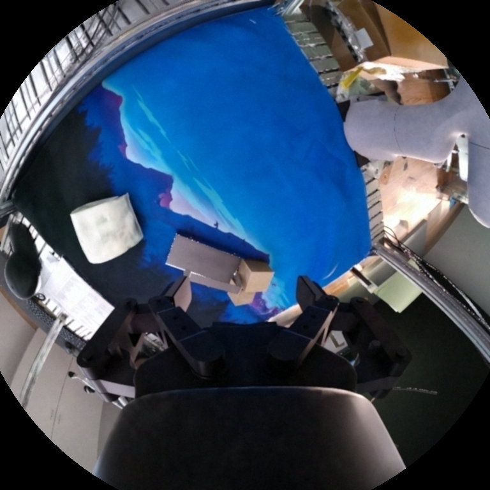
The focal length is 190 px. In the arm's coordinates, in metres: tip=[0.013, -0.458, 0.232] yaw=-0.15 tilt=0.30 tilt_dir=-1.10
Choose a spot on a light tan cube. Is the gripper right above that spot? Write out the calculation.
Light tan cube: at (258, 273)
Going straight down, the gripper lands at: (219, 202)
Error right in the image ≈ 0.074 m
Error up in the image ≈ -0.148 m
Image right, in the arm's axes = (cos(yaw), sin(yaw)) = (cos(-0.15), sin(-0.15)) = (0.989, -0.149)
Image up, in the arm's axes = (-sin(yaw), cos(yaw)) = (0.149, 0.989)
Move = error right × image right + error up × image up = 0.074 × (0.989, -0.149) + (-0.148) × (0.149, 0.989) = (0.051, -0.157) m
New position = tip + move = (0.013, -0.458) + (0.051, -0.157) = (0.064, -0.615) m
Length of the move = √(0.051² + (-0.157)²) = 0.165 m
Lined up (within 0.02 m)? 0.165 ≥ 0.02, so no
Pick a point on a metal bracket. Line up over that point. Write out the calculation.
Metal bracket: at (218, 273)
Going straight down, the gripper lands at: (219, 202)
Error right in the image ≈ -0.013 m
Error up in the image ≈ -0.178 m
Image right, in the arm's axes = (cos(yaw), sin(yaw)) = (cos(-0.15), sin(-0.15)) = (0.989, -0.149)
Image up, in the arm's axes = (-sin(yaw), cos(yaw)) = (0.149, 0.989)
Move = error right × image right + error up × image up = -0.013 × (0.989, -0.149) + (-0.178) × (0.149, 0.989) = (-0.039, -0.174) m
New position = tip + move = (0.013, -0.458) + (-0.039, -0.174) = (-0.026, -0.632) m
Length of the move = √((-0.039)² + (-0.174)²) = 0.178 m
Lined up already (within 0.02 m)? 0.178 ≥ 0.02, so no
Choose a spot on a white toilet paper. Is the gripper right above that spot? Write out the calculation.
White toilet paper: at (117, 217)
Going straight down, the gripper lands at: (219, 202)
Error right in the image ≈ -0.206 m
Error up in the image ≈ 0.006 m (as if seen from straight overhead; perspective puts the point's pixel below the landing spot)
Image right, in the arm's axes = (cos(yaw), sin(yaw)) = (cos(-0.15), sin(-0.15)) = (0.989, -0.149)
Image up, in the arm's axes = (-sin(yaw), cos(yaw)) = (0.149, 0.989)
Move = error right × image right + error up × image up = -0.206 × (0.989, -0.149) + 0.006 × (0.149, 0.989) = (-0.203, 0.037) m
New position = tip + move = (0.013, -0.458) + (-0.203, 0.037) = (-0.190, -0.421) m
Length of the move = √((-0.203)² + 0.037²) = 0.206 m
Lined up (within 0.02 m)? 0.206 ≥ 0.02, so no
